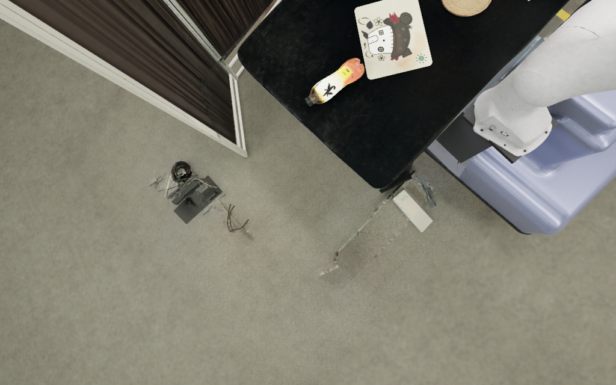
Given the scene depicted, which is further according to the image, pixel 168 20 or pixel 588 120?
pixel 168 20

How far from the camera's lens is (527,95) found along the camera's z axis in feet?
2.00

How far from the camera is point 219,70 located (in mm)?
1643

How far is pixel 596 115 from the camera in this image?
2.901 feet

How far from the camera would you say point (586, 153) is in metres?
0.99

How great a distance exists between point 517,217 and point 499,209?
3.63 inches

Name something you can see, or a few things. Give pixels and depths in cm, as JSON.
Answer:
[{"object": "drink bottle", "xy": [354, 67], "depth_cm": 96.1}]

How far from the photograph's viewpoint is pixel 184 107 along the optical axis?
3.943 ft

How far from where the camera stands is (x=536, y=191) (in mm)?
1228

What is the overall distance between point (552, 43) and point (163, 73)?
110.3 centimetres

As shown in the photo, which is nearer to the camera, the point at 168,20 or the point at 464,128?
the point at 464,128

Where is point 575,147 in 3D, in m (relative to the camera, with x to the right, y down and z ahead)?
(0.872, -0.146, 1.009)

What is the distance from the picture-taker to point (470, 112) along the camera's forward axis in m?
0.94

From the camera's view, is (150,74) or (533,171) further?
(533,171)

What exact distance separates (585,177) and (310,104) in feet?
3.67

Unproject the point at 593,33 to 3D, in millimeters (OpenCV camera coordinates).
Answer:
(514, -285, 557)

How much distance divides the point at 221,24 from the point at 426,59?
3.423 ft

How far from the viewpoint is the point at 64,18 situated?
2.338 ft
